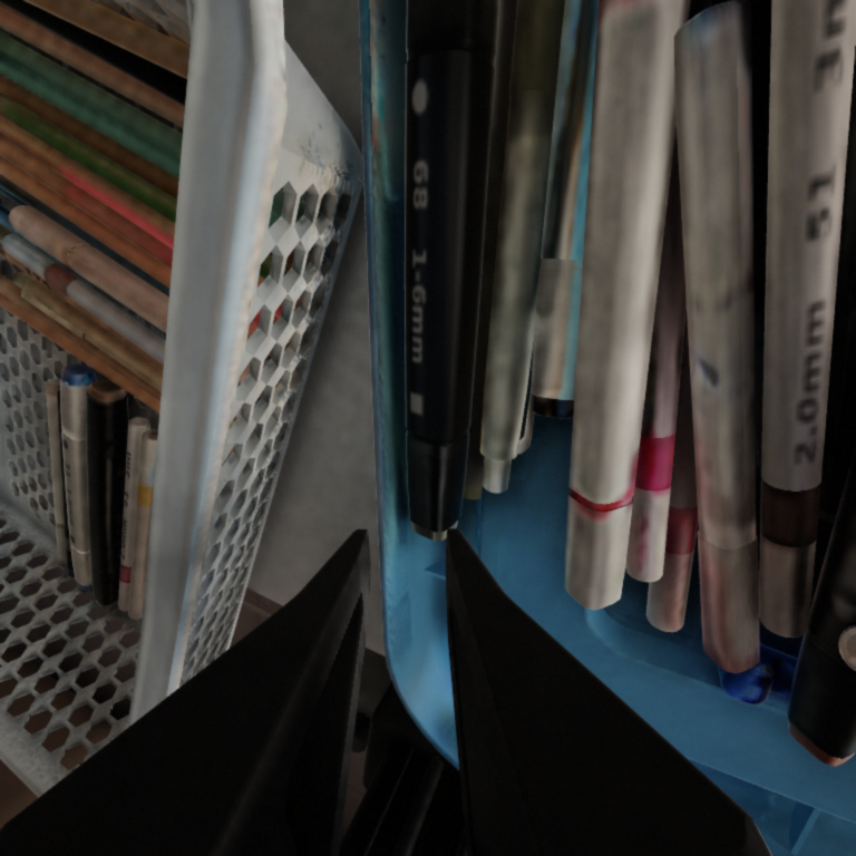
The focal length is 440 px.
<question>Fingertips: closer than 260 millimeters to the orange-brown pencil seen at (118, 244)?</question>
<answer>yep</answer>
<question>In the wrist camera's image, what's the vertical gap between the thick black marker seen at (438, 464) and the gripper's pointing direction? Use a full sentence.</question>
<answer>In end-effector coordinates, the vertical delta from the gripper's pointing axis to the thick black marker seen at (438, 464) is 12 millimeters up.</answer>
<question>How far forward until the jaws are level with the thick black marker seen at (438, 464)? Use a full sentence.</question>
<answer>Projected onto the approach axis, the distance from the fingertips to the thick black marker seen at (438, 464) comes to 20 millimeters.</answer>
<question>Q: in the gripper's own frame, how should the end effector translate to align with pixel (324, 120)? Use a full sentence.</question>
<answer>Lining up the fingers on pixel (324, 120) means moving them 17 millimeters left and 93 millimeters up.</answer>
<question>Work out how much the end effector should move sideways and vertically to point at the pale olive stick seen at (52, 304). Use a full sentence.</question>
<answer>The sideways and vertical offset from the gripper's axis to the pale olive stick seen at (52, 304) is 159 millimeters left and 35 millimeters up.</answer>
